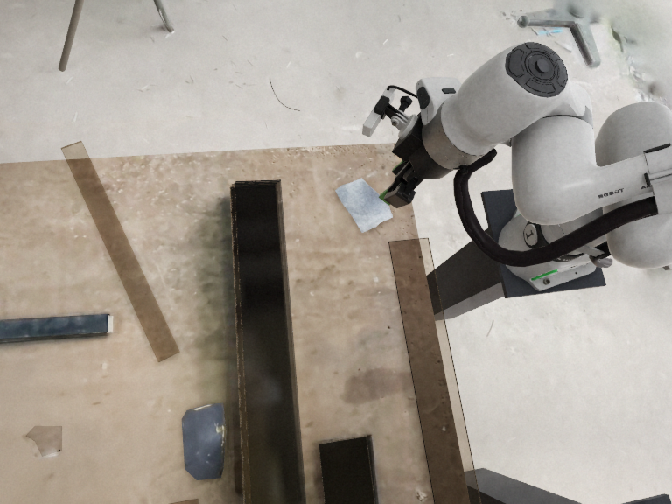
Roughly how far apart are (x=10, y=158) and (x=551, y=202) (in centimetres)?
187.9

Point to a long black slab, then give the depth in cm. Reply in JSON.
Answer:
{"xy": [264, 232], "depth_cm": 90.6}

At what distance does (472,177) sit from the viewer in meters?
1.97

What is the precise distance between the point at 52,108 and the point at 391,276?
155.6cm

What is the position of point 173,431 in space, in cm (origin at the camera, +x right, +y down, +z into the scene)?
(-28.4, 31.5, 84.8)

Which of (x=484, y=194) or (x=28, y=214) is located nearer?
(x=28, y=214)

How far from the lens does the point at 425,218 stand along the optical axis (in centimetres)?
188.9

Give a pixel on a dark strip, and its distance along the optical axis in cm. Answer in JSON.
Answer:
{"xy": [241, 366], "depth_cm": 84.2}

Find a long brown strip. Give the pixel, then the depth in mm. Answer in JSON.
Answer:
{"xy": [434, 388], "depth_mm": 919}

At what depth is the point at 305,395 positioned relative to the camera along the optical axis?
0.89m

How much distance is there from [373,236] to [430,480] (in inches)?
18.94

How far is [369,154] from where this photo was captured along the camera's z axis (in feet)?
3.45

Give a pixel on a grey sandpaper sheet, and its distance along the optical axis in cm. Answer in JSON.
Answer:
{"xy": [361, 199], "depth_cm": 100.6}

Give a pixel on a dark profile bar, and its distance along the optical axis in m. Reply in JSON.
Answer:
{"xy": [36, 325], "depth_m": 0.858}

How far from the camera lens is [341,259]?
3.198 feet

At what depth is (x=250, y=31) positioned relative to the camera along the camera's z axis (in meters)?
2.03

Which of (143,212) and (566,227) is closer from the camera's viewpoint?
(566,227)

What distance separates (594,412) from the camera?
1.75 m

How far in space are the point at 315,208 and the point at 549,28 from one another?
192.6 cm

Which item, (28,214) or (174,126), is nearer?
(28,214)

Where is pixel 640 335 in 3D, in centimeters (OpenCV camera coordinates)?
(122.2, 33.6, 186.2)

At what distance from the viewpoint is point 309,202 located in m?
1.00
